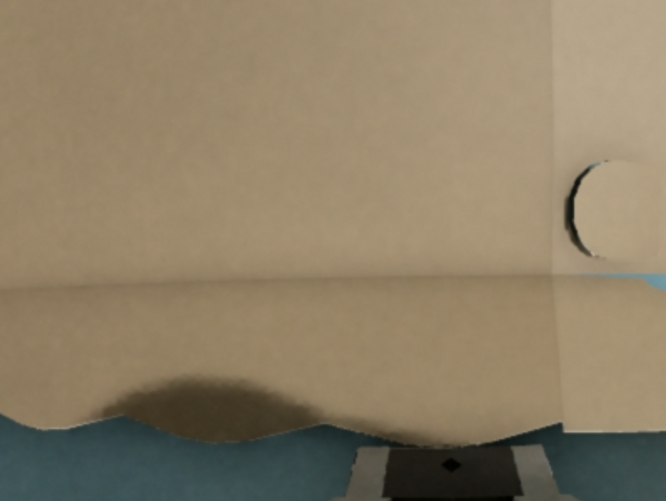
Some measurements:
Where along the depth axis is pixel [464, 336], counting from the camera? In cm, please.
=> 9.3cm
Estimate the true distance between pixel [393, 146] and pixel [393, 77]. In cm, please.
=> 1.2cm
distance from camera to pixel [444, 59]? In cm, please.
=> 9.4cm
